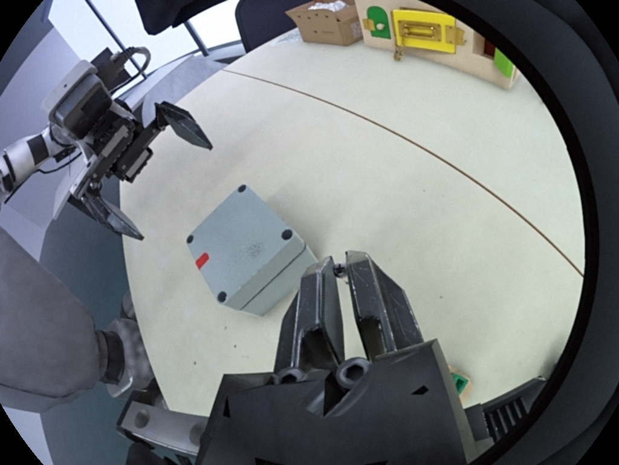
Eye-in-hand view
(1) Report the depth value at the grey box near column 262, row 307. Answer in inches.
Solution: roughly 7.6 inches
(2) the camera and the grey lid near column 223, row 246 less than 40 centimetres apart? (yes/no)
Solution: yes
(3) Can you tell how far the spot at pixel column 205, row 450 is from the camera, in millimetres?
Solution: roughly 21 millimetres
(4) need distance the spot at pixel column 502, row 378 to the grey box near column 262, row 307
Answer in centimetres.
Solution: roughly 20.5 centimetres
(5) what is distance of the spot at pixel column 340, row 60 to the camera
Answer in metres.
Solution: roughly 0.387 metres
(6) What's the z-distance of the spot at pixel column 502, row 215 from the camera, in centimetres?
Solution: roughly 17.7 centimetres
